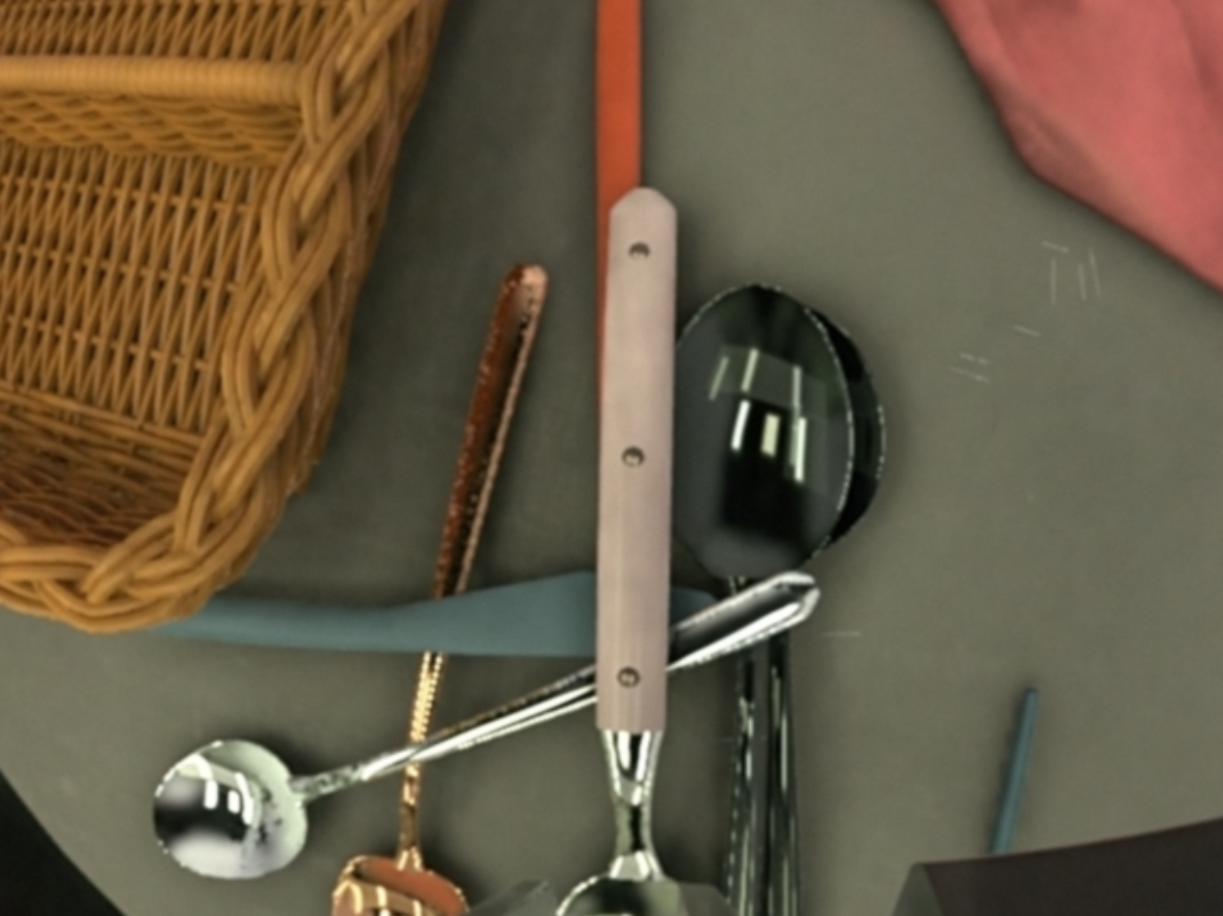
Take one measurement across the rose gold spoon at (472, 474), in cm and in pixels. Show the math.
Real size ≈ 7.3 cm
Edge pixels: (439, 597), (529, 266)
Apparent size = sqrt((529 - 439)^2 + (597 - 266)^2) = 343 px
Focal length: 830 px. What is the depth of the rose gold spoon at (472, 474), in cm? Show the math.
Distance from the camera = focal length * real size / apparent size = 830 * 7.3 / 343 = 17.7 cm
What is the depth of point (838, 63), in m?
0.188
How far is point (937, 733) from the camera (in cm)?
16.7
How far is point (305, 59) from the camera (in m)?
0.184
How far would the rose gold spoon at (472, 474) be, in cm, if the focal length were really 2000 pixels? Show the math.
Distance from the camera = focal length * real size / apparent size = 2000 * 7.3 / 343 = 42.6 cm
